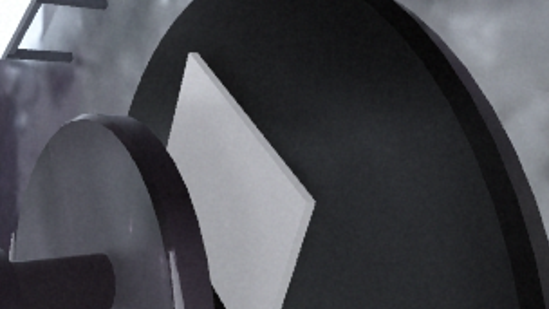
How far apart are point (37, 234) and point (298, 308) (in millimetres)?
63

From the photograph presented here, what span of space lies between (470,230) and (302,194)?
3.1cm

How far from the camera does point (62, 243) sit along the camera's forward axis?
14.7 cm

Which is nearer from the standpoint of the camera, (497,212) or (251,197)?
(497,212)

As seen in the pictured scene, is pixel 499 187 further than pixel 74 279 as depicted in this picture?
No

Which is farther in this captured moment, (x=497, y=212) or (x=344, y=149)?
(x=344, y=149)

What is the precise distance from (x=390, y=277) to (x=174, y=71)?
0.229ft

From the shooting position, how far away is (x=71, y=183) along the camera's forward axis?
14.3 centimetres

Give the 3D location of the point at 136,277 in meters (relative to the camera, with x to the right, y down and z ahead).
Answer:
(-0.021, 0.019, 0.121)

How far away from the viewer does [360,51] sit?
0.355 ft

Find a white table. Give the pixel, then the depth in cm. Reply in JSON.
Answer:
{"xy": [13, 18], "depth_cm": 166.6}

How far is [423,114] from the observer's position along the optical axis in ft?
0.322

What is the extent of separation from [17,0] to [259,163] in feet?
5.383

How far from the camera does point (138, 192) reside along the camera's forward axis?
0.396ft

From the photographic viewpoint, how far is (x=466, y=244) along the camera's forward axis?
92 millimetres

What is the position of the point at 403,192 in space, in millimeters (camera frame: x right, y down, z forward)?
(17, 5, 101)

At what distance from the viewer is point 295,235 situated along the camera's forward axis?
0.383 feet

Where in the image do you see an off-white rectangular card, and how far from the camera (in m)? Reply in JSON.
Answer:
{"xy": [255, 230], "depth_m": 0.126}

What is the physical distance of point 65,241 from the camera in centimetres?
14.5
